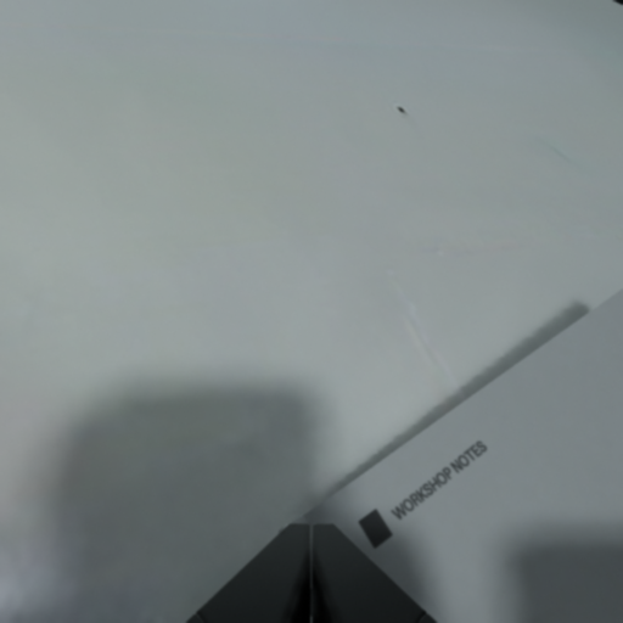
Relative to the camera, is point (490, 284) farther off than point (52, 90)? no
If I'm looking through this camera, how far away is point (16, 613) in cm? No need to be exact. 10
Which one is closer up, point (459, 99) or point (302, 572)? point (302, 572)
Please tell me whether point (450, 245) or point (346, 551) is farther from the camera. point (450, 245)
